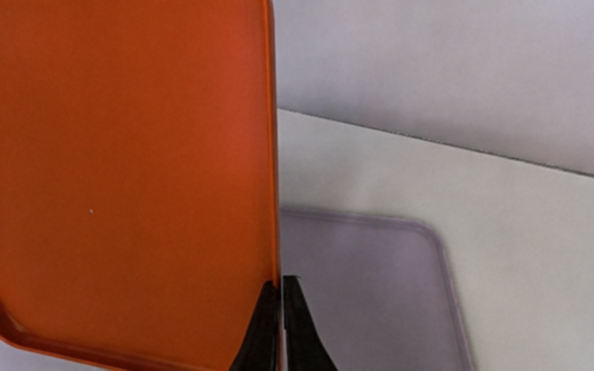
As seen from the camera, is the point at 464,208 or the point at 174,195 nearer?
the point at 174,195

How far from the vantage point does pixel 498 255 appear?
268 millimetres

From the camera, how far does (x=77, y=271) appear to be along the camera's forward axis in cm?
12.2

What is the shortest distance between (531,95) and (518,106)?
0.76 inches

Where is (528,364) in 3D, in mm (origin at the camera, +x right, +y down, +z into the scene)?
(212, 164, 203)

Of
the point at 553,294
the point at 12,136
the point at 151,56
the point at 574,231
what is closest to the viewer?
the point at 151,56

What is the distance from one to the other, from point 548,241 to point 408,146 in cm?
22.0

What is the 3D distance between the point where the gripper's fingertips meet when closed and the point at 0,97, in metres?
0.149

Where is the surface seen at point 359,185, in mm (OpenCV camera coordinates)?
(101, -1, 358)

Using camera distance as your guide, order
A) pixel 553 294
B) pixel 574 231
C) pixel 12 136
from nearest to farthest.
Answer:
pixel 12 136 → pixel 553 294 → pixel 574 231

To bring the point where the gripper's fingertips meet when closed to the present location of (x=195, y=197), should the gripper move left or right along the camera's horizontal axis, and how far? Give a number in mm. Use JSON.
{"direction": "left", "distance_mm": 36}

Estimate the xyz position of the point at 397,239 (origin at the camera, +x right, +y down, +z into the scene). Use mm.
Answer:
(131, 71, 290)

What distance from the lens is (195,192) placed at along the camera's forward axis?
0.094 meters

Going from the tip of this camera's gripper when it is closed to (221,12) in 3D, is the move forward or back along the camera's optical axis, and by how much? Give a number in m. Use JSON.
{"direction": "back", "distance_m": 0.024}

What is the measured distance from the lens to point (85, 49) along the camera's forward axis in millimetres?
85

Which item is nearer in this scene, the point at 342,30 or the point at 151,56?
the point at 151,56

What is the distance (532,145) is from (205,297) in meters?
0.519

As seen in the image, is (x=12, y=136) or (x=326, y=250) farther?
(x=326, y=250)

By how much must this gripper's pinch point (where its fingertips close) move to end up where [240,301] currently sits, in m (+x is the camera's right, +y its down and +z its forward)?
(-0.020, 0.011, 0.010)

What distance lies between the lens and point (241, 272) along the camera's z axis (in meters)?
0.102

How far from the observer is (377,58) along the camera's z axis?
38.5cm

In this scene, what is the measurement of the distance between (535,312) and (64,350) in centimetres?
40.1

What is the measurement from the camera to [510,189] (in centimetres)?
32.6

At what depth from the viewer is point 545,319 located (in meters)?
0.224

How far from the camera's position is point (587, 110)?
1.009ft

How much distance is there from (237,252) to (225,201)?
2.4 centimetres

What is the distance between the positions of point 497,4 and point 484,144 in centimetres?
21.5
